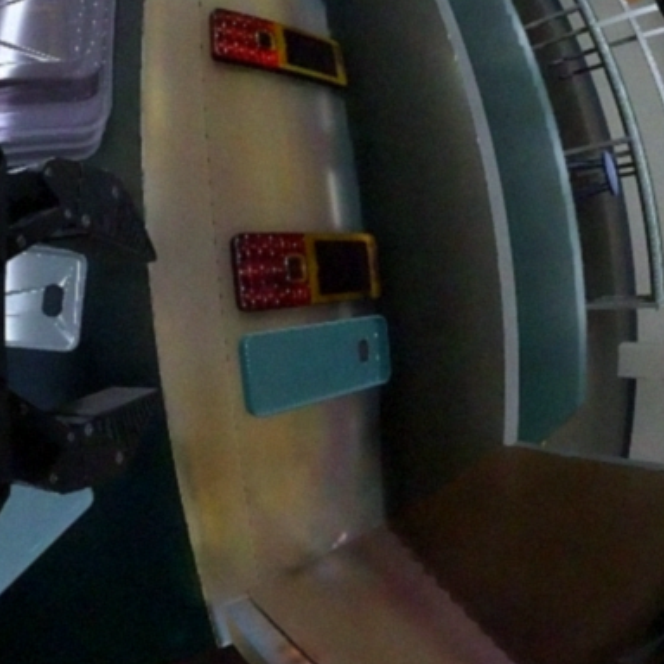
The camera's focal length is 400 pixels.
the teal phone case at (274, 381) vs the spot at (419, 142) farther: the spot at (419, 142)
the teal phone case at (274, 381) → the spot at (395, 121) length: 29.6cm
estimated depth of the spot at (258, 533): 28.5cm
